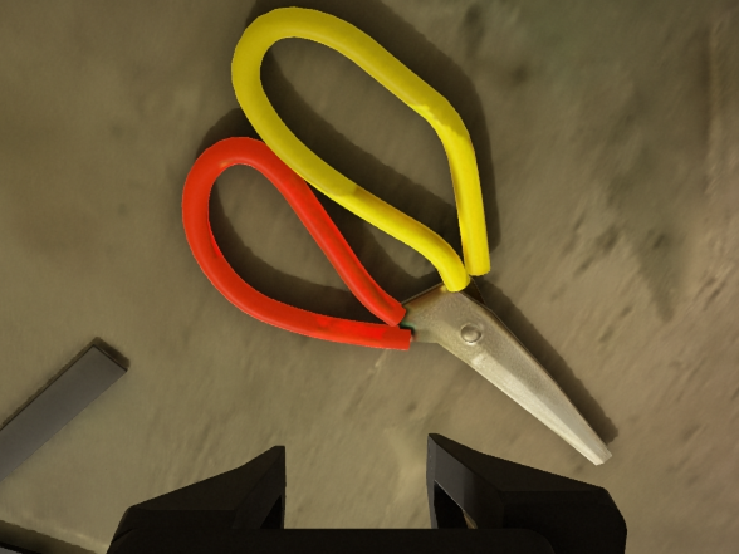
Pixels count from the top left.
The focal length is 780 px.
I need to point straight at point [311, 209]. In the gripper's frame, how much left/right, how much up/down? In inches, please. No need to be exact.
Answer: 1 in left / 2 in up.
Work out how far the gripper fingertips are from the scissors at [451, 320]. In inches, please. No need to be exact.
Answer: 4 in.
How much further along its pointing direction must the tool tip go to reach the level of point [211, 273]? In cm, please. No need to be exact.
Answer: 8 cm.
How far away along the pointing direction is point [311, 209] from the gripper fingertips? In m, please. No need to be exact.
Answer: 0.07 m.
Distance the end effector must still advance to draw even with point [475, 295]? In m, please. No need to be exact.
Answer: 0.09 m.
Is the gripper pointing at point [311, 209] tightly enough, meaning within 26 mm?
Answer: Nope.
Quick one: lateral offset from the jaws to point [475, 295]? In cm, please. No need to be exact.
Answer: 5 cm right.
